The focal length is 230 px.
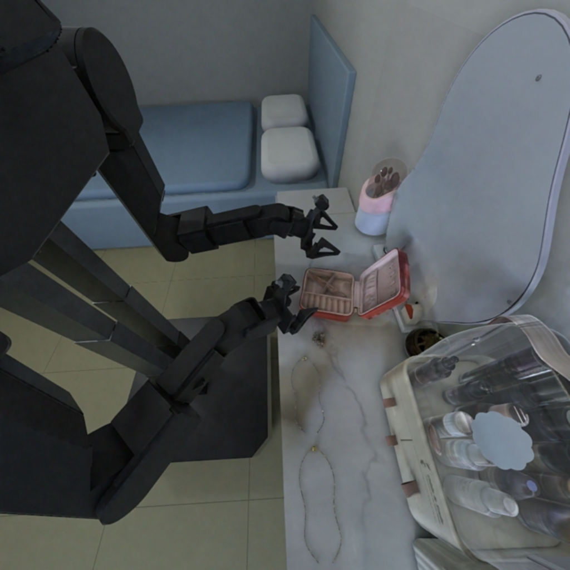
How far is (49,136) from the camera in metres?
0.252

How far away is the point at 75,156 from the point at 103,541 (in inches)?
57.17

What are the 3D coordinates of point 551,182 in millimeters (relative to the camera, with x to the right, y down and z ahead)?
(327, -126, 285)

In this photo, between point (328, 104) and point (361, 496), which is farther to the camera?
point (328, 104)

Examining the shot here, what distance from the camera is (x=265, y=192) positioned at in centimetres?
153.4

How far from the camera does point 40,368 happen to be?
1.352 metres

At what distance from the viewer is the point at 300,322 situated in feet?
1.692

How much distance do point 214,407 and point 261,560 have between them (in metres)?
0.594

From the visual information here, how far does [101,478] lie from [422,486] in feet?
1.565

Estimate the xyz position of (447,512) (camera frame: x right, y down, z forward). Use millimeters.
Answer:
(218, 306, 312)

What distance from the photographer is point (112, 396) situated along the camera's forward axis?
1254mm

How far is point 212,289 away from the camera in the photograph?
5.316 feet

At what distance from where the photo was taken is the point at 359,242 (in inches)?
31.37

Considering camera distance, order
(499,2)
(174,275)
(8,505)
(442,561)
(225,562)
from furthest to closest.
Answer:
(174,275)
(225,562)
(499,2)
(442,561)
(8,505)

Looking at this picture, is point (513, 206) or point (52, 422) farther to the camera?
point (513, 206)

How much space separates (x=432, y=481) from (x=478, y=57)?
2.168 ft

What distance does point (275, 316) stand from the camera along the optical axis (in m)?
0.486

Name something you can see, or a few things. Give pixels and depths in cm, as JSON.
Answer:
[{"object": "pot lid", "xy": [431, 340], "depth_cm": 53.1}]
